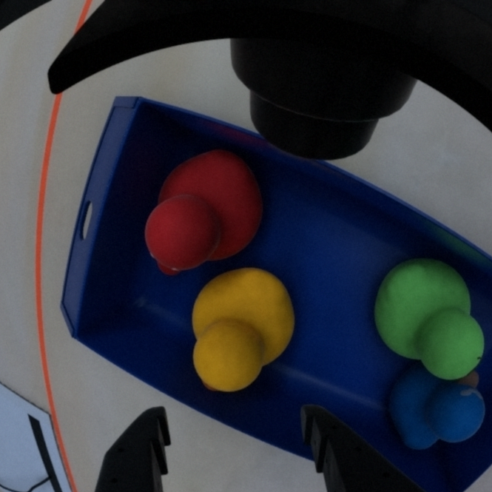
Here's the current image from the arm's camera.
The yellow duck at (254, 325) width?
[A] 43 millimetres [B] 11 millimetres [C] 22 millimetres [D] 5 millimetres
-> A
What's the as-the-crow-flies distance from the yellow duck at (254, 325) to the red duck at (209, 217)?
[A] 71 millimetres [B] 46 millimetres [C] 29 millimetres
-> B
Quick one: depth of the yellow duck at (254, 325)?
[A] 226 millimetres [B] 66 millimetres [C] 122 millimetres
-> C
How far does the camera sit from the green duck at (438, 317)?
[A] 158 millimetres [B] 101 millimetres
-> B
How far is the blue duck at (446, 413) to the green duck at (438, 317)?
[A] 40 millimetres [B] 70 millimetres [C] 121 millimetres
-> A
